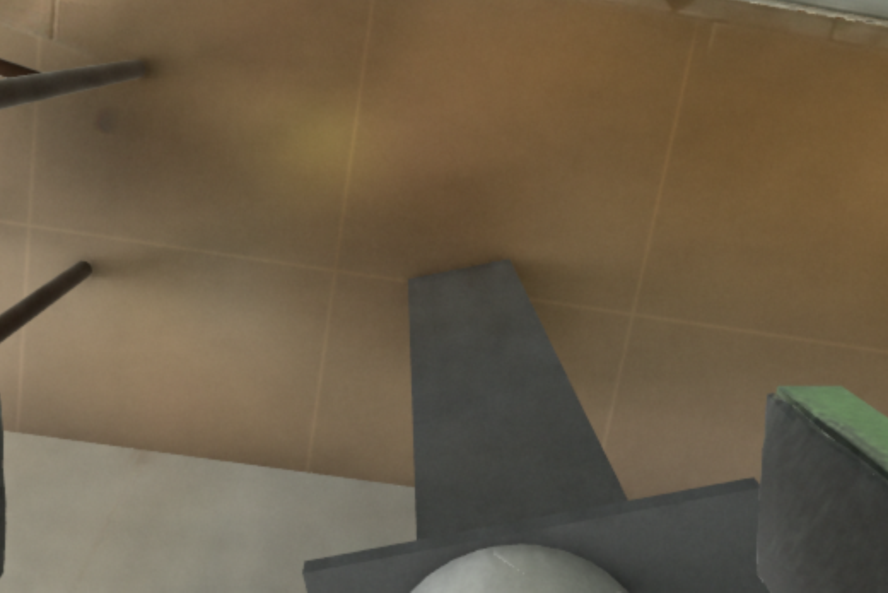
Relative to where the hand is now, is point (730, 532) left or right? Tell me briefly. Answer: With the gripper as reference, point (730, 532) sits to the right.
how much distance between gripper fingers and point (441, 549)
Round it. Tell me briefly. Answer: Straight-line range from the fingertips to point (441, 549): 39 cm.
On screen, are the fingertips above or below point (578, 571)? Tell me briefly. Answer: The fingertips appear above point (578, 571) in the photo.
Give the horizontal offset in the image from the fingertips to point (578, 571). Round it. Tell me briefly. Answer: Relative to the jaws, the side-to-side position of point (578, 571) is 9 cm to the right.
